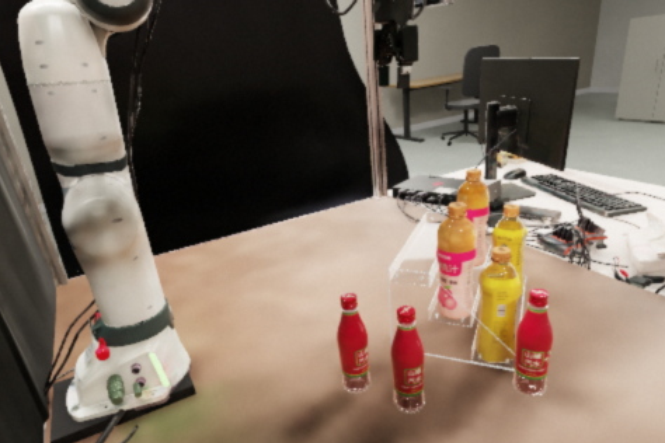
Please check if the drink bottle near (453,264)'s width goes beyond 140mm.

No

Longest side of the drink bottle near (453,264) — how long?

150mm

